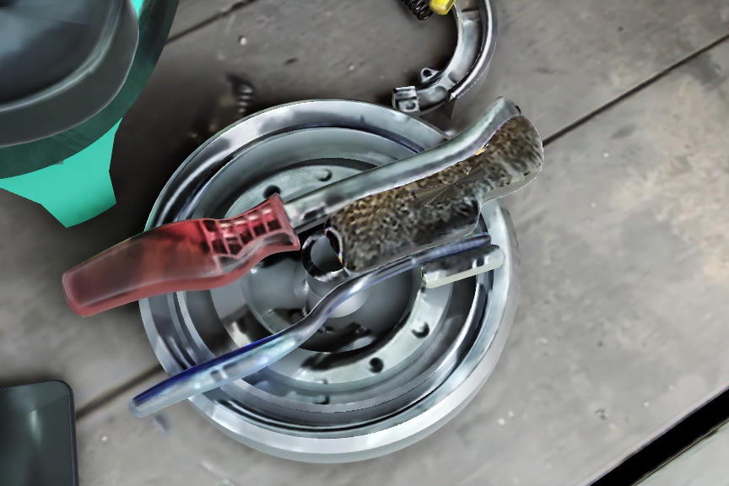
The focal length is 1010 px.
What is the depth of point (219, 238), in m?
0.478
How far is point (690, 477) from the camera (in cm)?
50.8
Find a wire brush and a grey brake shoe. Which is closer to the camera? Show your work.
Wire brush: pixel (405, 224), depth ≈ 48.9 cm
Grey brake shoe: pixel (429, 91), depth ≈ 56.1 cm
Depths: 48.9 < 56.1
Closer: wire brush
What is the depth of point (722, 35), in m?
0.608
